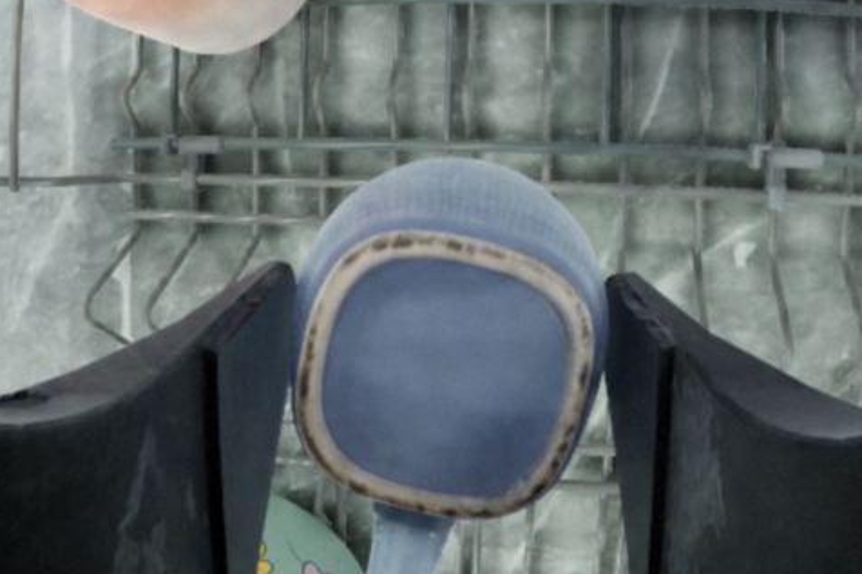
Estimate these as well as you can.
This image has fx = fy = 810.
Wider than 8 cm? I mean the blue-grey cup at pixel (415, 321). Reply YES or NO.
NO.

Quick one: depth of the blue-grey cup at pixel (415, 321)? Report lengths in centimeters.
11.6

